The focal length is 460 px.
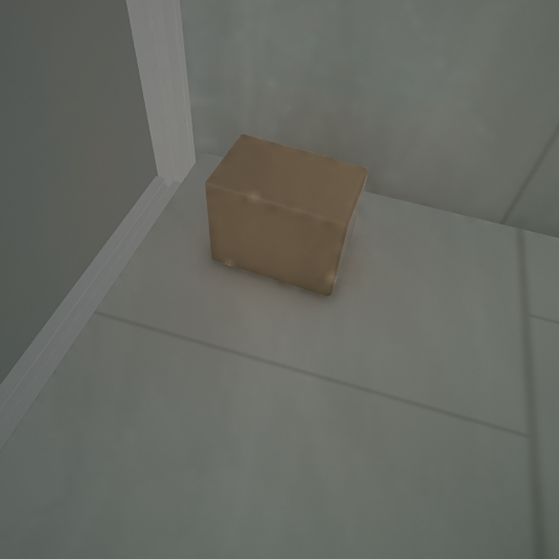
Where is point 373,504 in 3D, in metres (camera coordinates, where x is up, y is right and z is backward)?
(-0.151, 0.063, -0.310)

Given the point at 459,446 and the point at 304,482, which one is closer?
the point at 304,482

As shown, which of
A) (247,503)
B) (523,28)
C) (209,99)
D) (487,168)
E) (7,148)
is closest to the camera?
(247,503)

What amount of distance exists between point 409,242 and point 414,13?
0.669 ft

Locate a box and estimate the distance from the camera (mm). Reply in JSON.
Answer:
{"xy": [302, 234], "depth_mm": 366}

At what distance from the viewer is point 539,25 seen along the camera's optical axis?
0.369 metres

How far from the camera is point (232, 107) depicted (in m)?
0.512

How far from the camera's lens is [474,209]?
0.519 metres

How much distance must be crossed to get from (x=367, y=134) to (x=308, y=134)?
65 millimetres

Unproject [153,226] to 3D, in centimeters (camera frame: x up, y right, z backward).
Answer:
(5.1, -12.3, -45.8)

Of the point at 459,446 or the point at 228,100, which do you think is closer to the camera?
the point at 459,446

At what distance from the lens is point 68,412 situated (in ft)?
1.112

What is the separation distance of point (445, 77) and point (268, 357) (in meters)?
0.301

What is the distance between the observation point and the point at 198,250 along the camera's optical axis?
442 mm

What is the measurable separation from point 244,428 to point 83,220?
253mm

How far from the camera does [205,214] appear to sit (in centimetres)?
47.3

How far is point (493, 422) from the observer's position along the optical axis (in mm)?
351

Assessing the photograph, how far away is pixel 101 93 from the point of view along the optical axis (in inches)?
16.50
